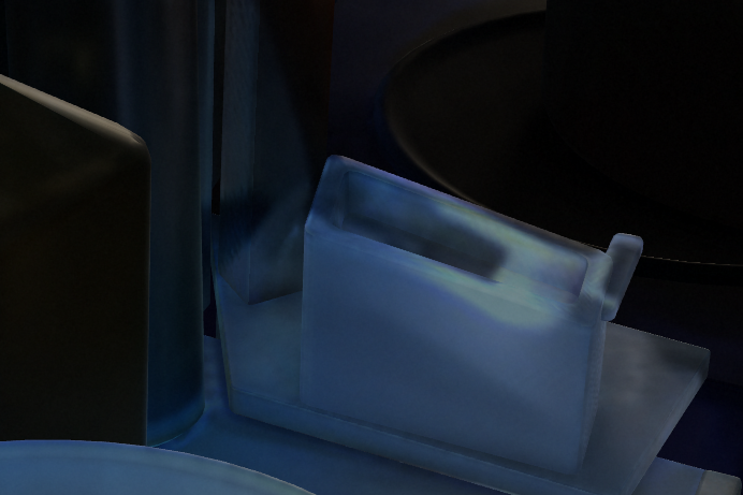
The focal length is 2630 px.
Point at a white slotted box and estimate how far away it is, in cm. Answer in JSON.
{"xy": [518, 351], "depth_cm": 79.7}
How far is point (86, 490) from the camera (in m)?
0.541
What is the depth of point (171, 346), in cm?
81.5
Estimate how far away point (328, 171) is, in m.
0.832
